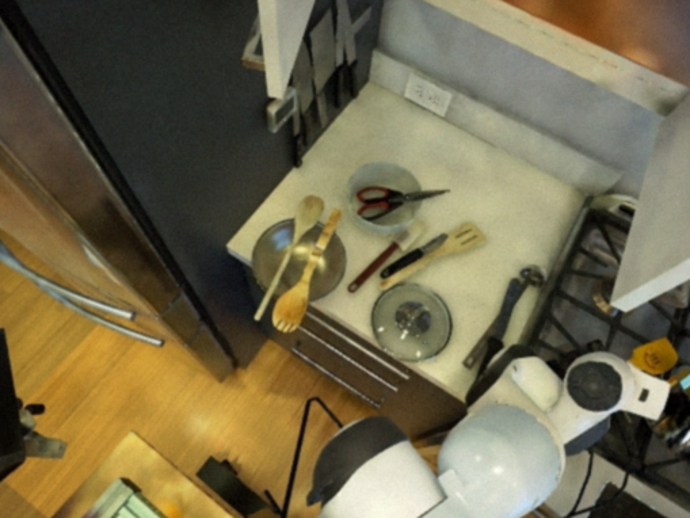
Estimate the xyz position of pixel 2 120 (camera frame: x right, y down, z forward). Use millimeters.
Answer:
(-350, -142, 472)

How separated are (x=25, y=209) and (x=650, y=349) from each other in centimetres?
115.8

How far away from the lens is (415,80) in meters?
1.197

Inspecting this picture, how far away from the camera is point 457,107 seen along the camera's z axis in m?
1.197

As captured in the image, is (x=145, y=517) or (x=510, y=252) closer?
(x=145, y=517)

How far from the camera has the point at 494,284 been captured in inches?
41.50

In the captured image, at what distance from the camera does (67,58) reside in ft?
1.551

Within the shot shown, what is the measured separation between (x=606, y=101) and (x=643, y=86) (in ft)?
1.410

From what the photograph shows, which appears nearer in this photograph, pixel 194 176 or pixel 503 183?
pixel 194 176

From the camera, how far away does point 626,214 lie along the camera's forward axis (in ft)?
3.594

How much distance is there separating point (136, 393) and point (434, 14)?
162.6 centimetres

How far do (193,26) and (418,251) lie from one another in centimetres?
64.4

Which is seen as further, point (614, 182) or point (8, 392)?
point (614, 182)

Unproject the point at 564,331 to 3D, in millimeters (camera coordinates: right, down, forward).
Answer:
(461, 152, 968)

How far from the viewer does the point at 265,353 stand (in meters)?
1.859

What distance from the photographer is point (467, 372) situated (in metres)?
0.963

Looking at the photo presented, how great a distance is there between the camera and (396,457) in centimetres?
44.2
